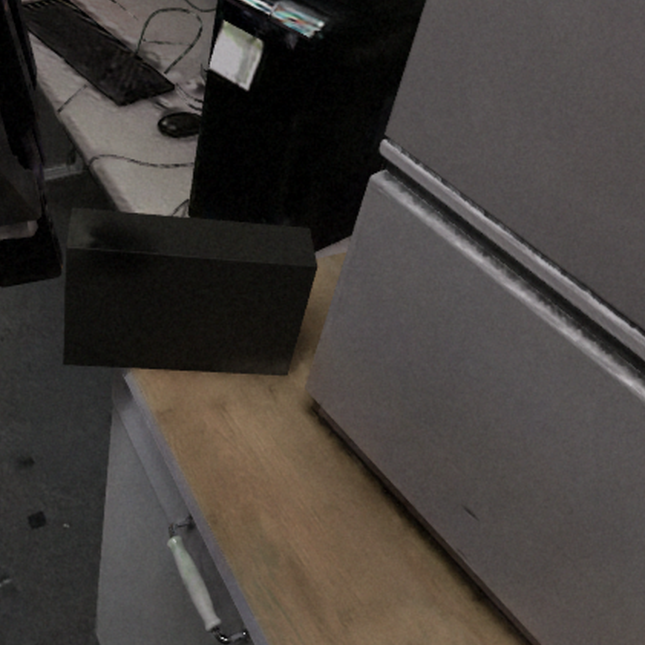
* **front-most of the spot at pixel (448, 196), the keyboard seen at (62, 31):** The spot at pixel (448, 196).
* **which farther the spot at pixel (100, 339) or the mouse seen at (178, 129):** The mouse seen at (178, 129).
* **the spot at pixel (337, 414) distance from lens:** 82 cm.
* **the mouse seen at (178, 129) / the keyboard seen at (62, 31) distance:** 46 cm.
* **the spot at pixel (434, 622) range from camera:** 75 cm.
